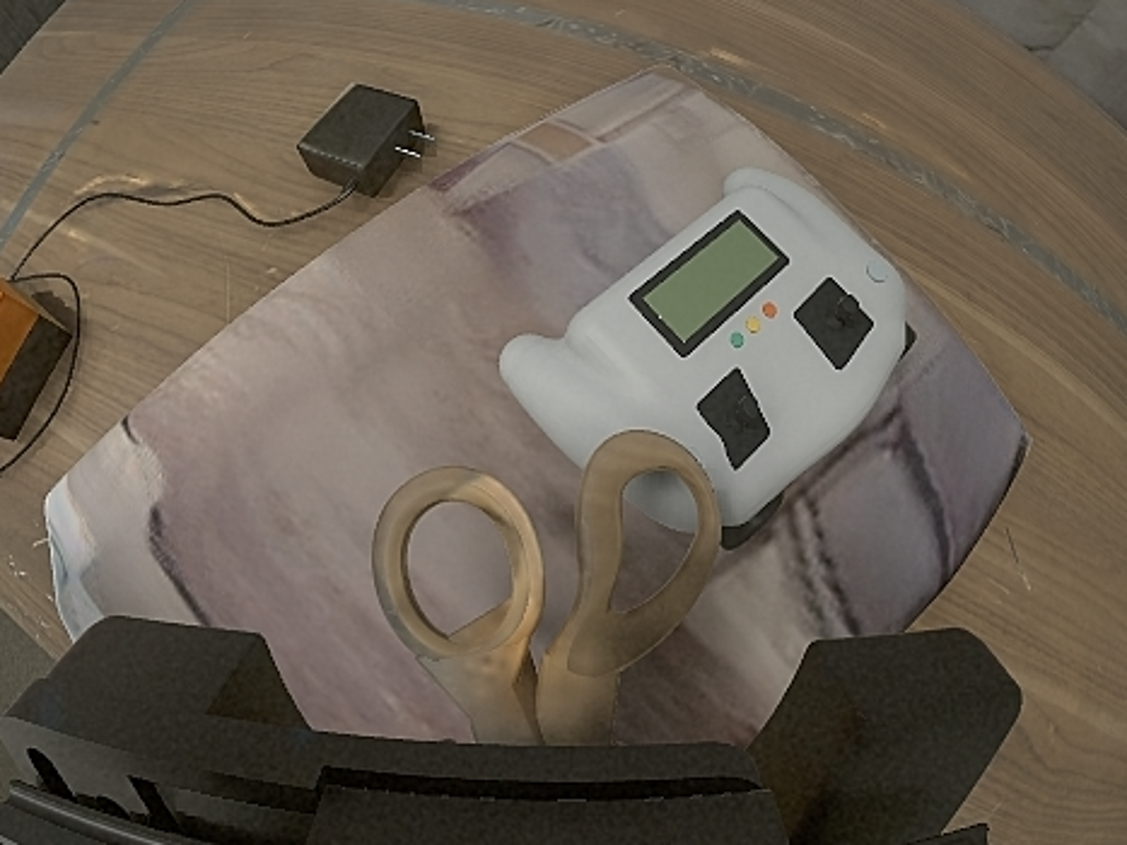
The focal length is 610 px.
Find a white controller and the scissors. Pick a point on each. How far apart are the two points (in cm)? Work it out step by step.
White controller: at (701, 329), depth ≈ 18.3 cm
Scissors: at (590, 669), depth ≈ 14.4 cm
Gap in the image plane ≈ 10.4 cm
Depth gap = 18.3 - 14.4 = 3.9 cm
Total distance = √(gap in the image plane² + depth gap²) = √(10.4² + 3.9²) = 11.1 cm
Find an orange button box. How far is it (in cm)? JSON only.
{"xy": [8, 339], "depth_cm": 24.0}
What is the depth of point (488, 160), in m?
0.247
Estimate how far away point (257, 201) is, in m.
0.291
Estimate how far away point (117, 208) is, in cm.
30.0
